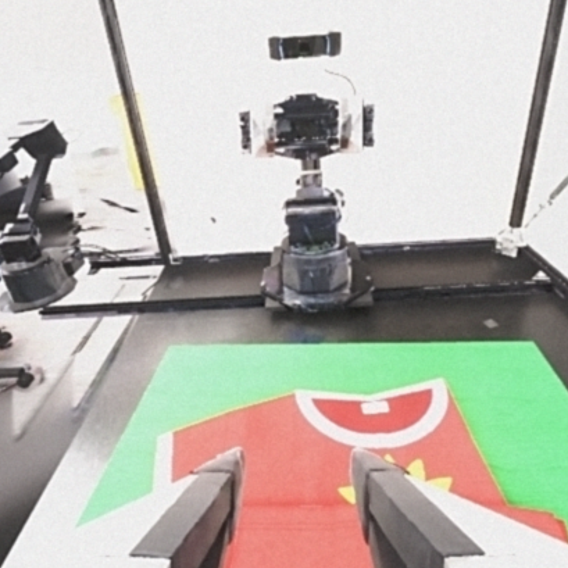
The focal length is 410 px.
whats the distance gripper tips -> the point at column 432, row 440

From the fingertips, the distance to the point at column 432, row 440 comes to 279 mm.

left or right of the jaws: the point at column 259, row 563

In the photo, the point at column 259, row 563 is found to the left of the gripper.

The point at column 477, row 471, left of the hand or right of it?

With the gripper as reference, the point at column 477, row 471 sits to the right.

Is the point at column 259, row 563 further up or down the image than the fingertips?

The point at column 259, row 563 is further down in the image.

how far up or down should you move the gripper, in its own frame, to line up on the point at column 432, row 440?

For the arm to point straight at the point at column 432, row 440, its up/down shift in gripper coordinates is 130 mm down.

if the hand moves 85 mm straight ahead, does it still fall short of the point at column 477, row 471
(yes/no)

yes

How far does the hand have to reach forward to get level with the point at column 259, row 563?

The fingertips would draw level with the point at column 259, row 563 after a forward move of 124 mm.

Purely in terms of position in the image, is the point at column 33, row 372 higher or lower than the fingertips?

In the image, the point at column 33, row 372 appears higher than the fingertips.

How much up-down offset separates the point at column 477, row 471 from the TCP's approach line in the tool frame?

For the arm to point straight at the point at column 477, row 471, its up/down shift in the gripper's own frame is 137 mm down.

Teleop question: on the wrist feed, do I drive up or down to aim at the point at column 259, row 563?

In the camera picture, the jaws need to travel toward the point at column 259, row 563 by going down.

